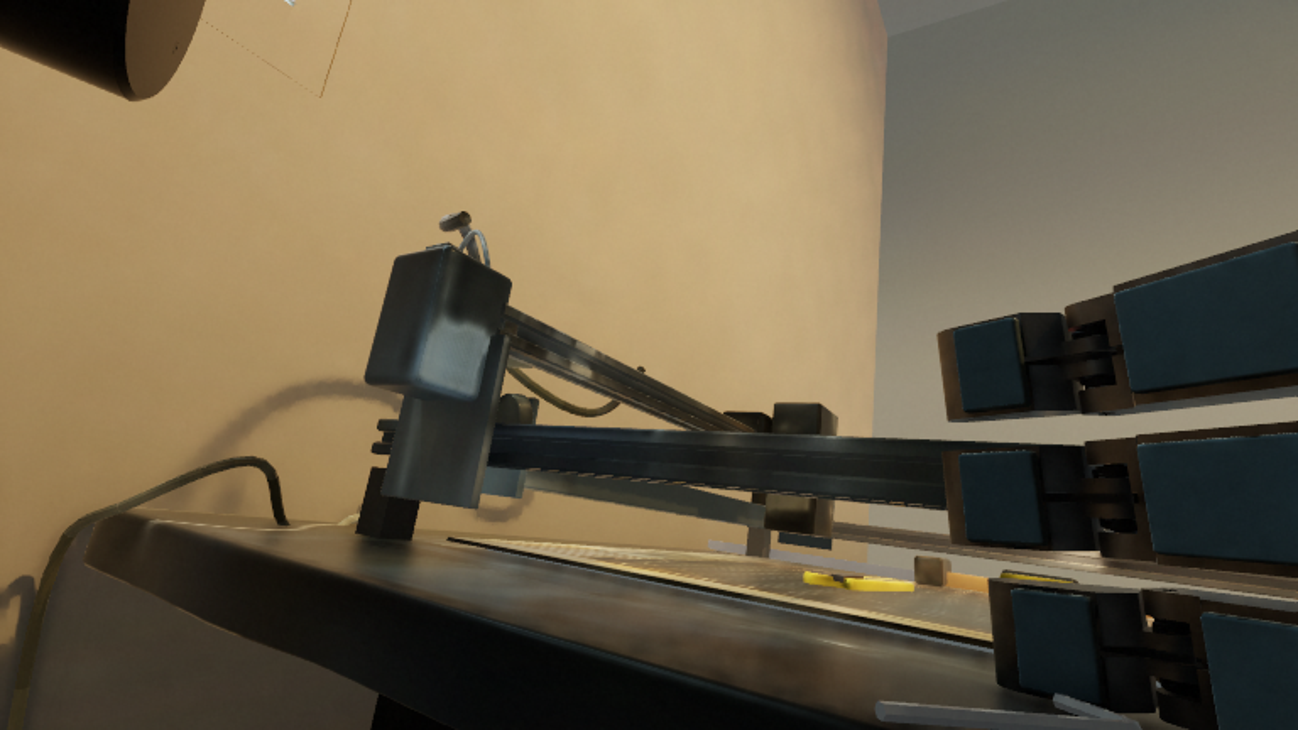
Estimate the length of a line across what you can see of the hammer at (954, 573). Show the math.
Physical size ≈ 6.6 cm
Edge pixels: (914, 569), (983, 577)
Size in pixels = √((983 − 914)² + (577 − 569)²) = 69 px
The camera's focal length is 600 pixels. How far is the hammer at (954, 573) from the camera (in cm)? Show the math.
Distance from the camera = focal length × physical size ÷ size in pixels = 600 × 6.6 ÷ 69 = 57.4 cm
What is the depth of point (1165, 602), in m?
0.128
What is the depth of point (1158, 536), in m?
0.119
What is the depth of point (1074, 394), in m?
0.143
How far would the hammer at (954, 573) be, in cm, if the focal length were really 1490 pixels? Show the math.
Distance from the camera = focal length × physical size ÷ size in pixels = 1490 × 6.6 ÷ 69 = 142.5 cm
